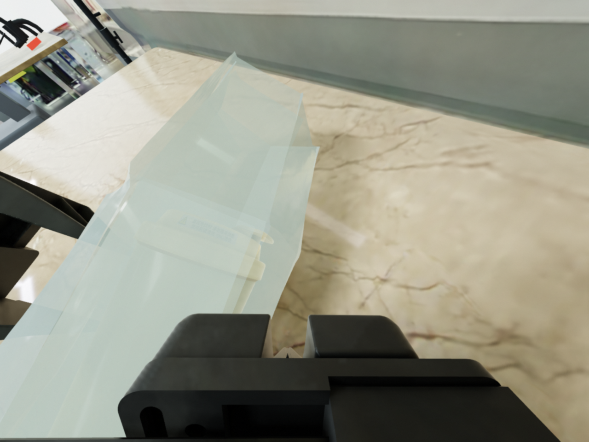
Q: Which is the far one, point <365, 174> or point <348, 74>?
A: point <348, 74>
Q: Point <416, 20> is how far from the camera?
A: 17.1 centimeters
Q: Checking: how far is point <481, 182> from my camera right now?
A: 17.5 centimeters
